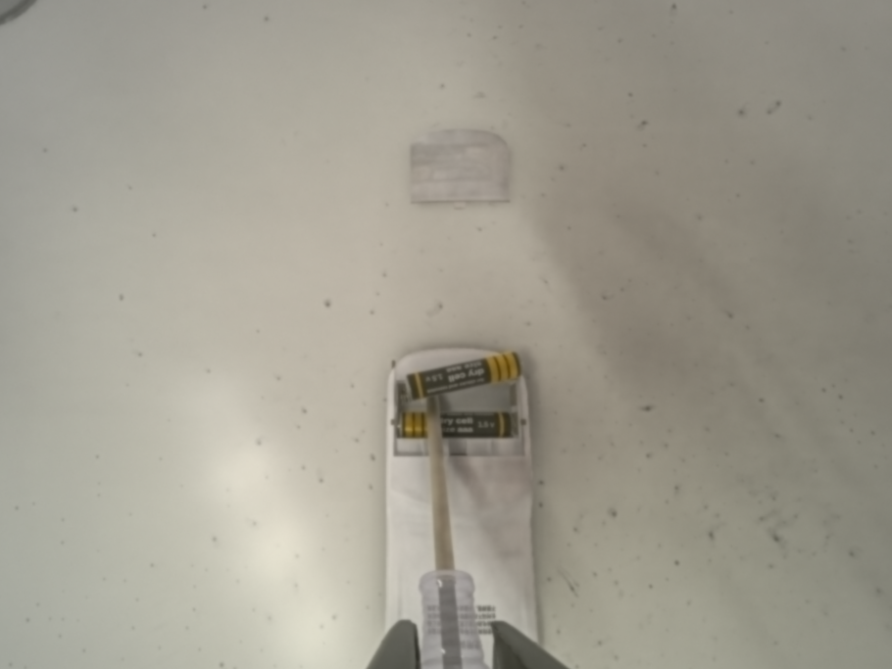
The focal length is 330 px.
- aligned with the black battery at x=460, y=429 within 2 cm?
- nope
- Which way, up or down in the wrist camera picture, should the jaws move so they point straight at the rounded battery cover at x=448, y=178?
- up
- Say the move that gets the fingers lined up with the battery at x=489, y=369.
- right 2.0 cm, up 6.3 cm
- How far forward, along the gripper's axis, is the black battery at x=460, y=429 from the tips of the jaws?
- 4.9 cm
